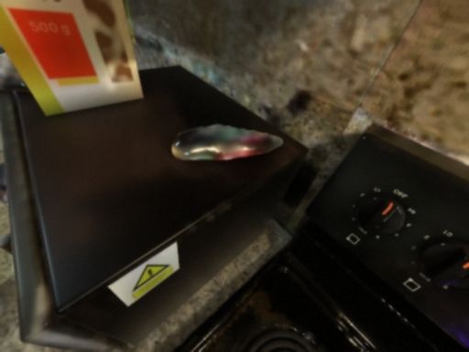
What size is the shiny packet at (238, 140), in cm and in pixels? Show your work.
Physical span ≈ 15.4 cm
Opposite edges: (173, 142), (282, 140)
Apparent span = √((282 - 173)² + (142 - 140)²) = 109 px
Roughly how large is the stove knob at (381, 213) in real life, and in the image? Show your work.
Physical span ≈ 4.7 cm
Opposite edges: (381, 195), (381, 233)
Apparent span = 233 - 195 = 38 px
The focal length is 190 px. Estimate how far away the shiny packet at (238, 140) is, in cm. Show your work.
Distance from the camera = focal length × physical span / apparent span = 190 × 15.4 / 109 = 26.8 cm
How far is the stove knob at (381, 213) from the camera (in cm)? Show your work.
Distance from the camera = focal length × physical span / apparent span = 190 × 4.7 / 38 = 23.5 cm
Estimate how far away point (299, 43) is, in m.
0.322
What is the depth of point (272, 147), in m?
0.275
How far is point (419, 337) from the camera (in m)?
0.266
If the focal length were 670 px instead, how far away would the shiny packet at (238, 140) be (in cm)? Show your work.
Distance from the camera = focal length × physical span / apparent span = 670 × 15.4 / 109 = 94.7 cm
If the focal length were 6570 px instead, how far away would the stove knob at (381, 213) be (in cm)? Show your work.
Distance from the camera = focal length × physical span / apparent span = 6570 × 4.7 / 38 = 812.6 cm
